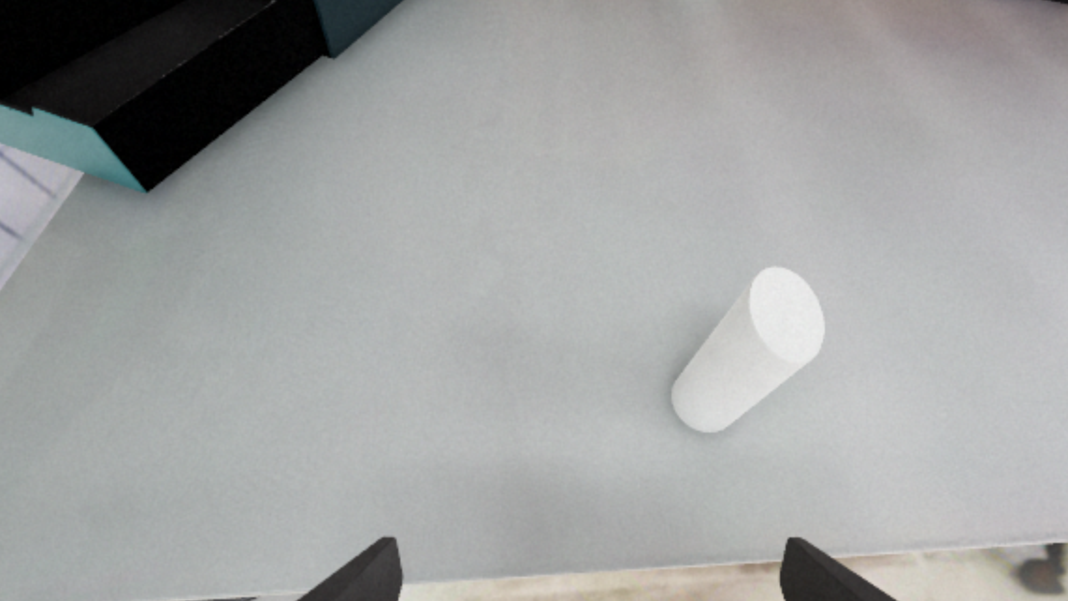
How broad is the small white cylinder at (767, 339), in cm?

3.2cm.

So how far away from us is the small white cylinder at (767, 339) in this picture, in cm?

15.2cm.

